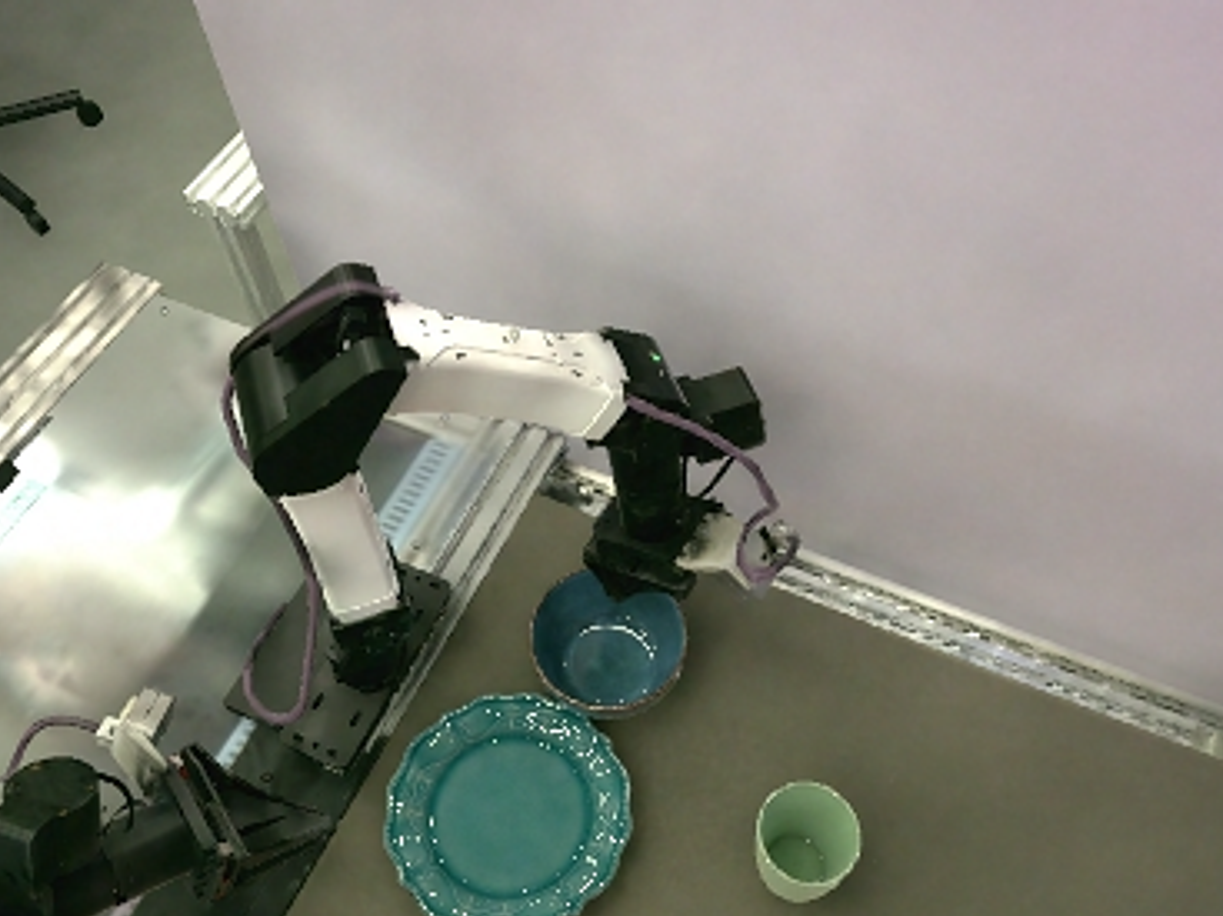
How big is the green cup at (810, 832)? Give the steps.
Actual span: about 9.0 cm
Opposite edges: (763, 880), (844, 799)
Span in pixels = sqrt((844 - 763)^2 + (880 - 799)^2) = 115 px
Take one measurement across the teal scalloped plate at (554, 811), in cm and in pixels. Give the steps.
Actual span: about 20.6 cm
Opposite edges: (386, 816), (629, 816)
Span in pixels = 629 - 386 = 243 px
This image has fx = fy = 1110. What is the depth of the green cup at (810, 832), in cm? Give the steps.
Distance from the camera = focal length * actual span / span in pixels = 1110 * 9.0 / 115 = 86.9 cm
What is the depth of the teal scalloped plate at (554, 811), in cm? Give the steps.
Distance from the camera = focal length * actual span / span in pixels = 1110 * 20.6 / 243 = 94.1 cm
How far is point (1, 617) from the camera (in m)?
1.071
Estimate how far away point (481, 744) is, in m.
0.982
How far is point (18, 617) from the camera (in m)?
1.070
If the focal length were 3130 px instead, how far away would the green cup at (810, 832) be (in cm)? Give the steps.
Distance from the camera = focal length * actual span / span in pixels = 3130 * 9.0 / 115 = 245.0 cm
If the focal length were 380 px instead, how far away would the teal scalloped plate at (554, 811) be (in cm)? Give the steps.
Distance from the camera = focal length * actual span / span in pixels = 380 * 20.6 / 243 = 32.2 cm
